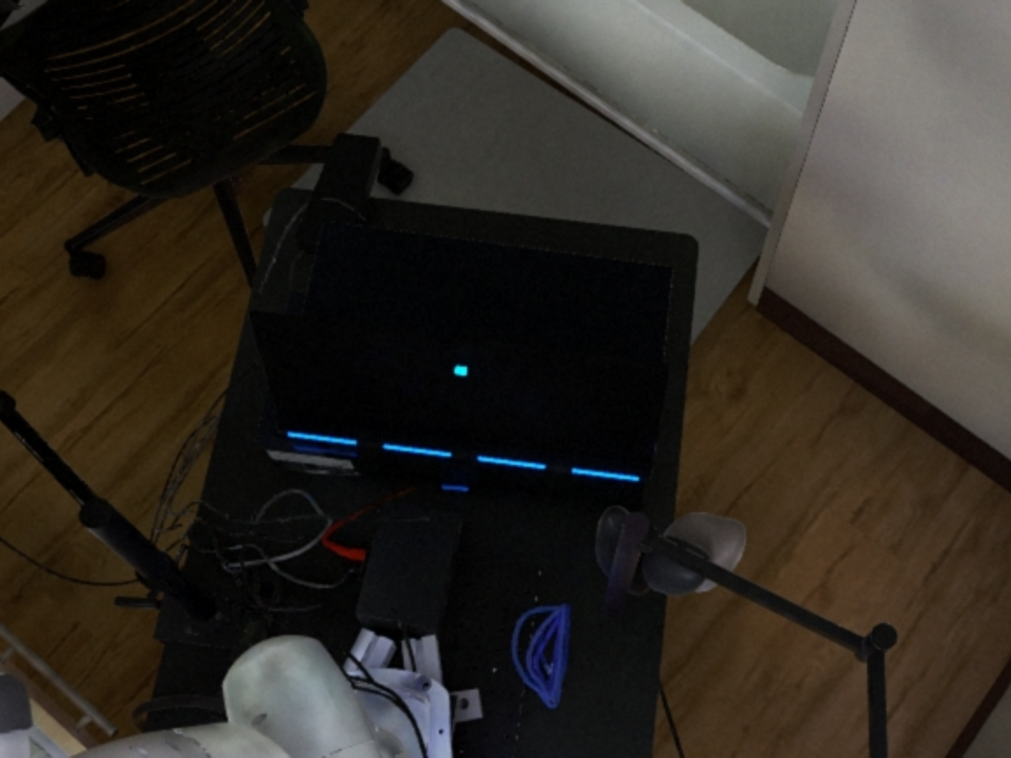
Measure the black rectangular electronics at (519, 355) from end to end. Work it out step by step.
True size ≈ 45.3 cm
Edges: (249, 321), (668, 374)
Apparent size = √((668 - 249)² + (374 - 321)²) = 422 px
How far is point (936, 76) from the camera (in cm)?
175.4
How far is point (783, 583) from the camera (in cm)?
238.3
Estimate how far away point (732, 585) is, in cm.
128.3
